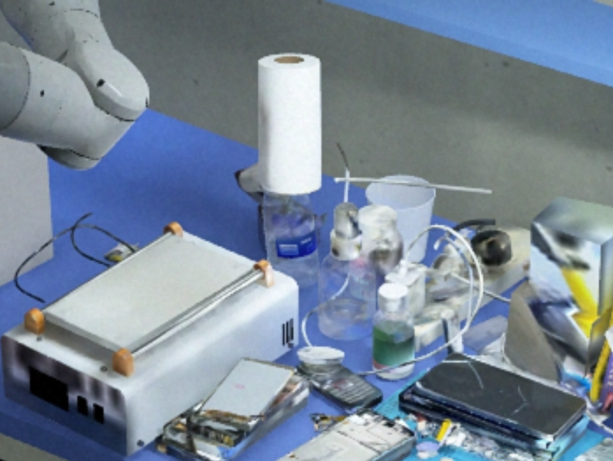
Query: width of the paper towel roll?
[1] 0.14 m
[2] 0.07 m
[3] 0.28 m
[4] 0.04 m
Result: [2]
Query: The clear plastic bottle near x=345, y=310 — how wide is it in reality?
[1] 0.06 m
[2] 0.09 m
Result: [1]
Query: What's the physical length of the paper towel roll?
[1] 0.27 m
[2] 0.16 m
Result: [2]
